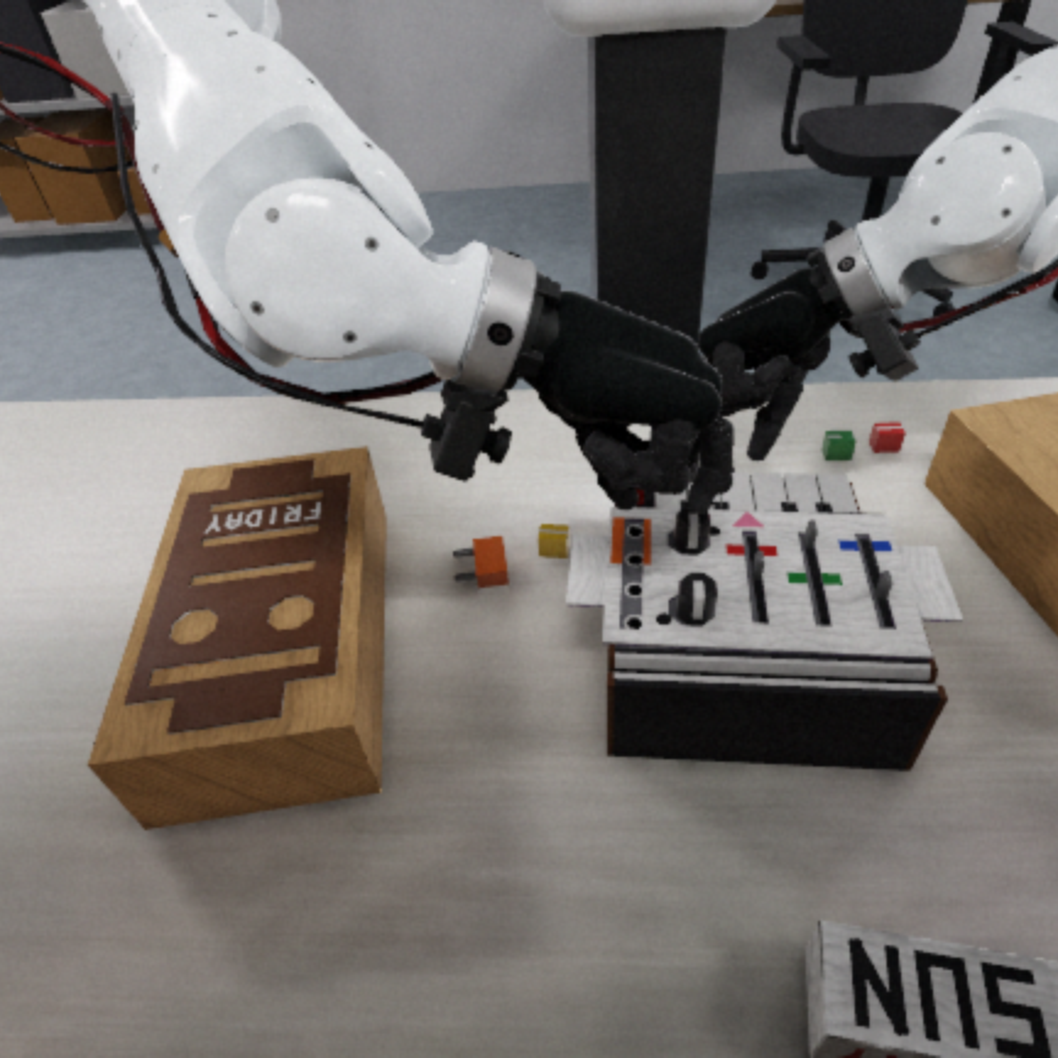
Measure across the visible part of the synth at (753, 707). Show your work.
Actual size ≈ 19.1 cm
Opposite edges: (607, 700), (937, 716)
Size in pixels = √((937 - 607)² + (716 - 700)²) = 330 px
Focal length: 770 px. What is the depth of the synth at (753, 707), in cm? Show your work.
Depth = focal length · actual size / size in pixels = 770 · 19.1 / 330 = 44.6 cm
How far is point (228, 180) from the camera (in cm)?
37.2
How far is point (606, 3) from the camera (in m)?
0.653
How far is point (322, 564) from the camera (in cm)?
53.4
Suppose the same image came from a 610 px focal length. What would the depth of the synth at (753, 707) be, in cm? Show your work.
Depth = focal length · actual size / size in pixels = 610 · 19.1 / 330 = 35.3 cm
